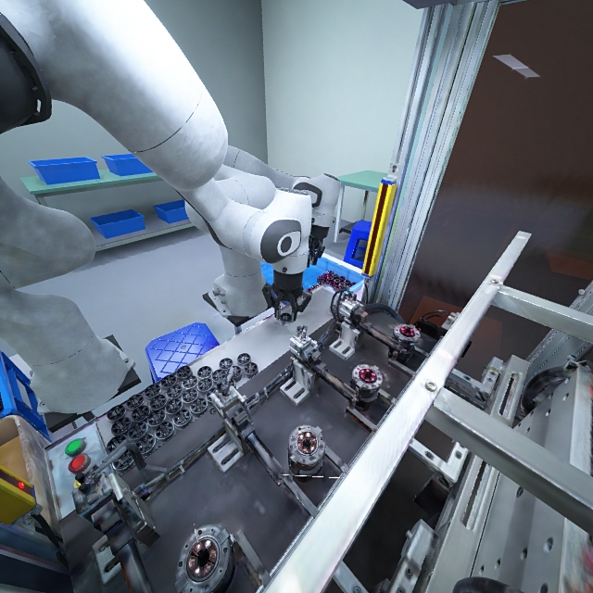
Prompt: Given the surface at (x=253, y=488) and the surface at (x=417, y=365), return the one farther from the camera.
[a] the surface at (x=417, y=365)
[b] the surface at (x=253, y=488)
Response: [a] the surface at (x=417, y=365)

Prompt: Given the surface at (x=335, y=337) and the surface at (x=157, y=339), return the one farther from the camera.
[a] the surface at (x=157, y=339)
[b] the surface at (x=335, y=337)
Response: [a] the surface at (x=157, y=339)

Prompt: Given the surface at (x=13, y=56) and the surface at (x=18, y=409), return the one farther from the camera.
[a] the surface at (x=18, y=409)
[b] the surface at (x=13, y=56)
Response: [a] the surface at (x=18, y=409)

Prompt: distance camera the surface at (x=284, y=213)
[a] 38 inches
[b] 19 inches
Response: [b] 19 inches

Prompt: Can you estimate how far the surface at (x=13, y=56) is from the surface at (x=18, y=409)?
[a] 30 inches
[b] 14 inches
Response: [a] 30 inches

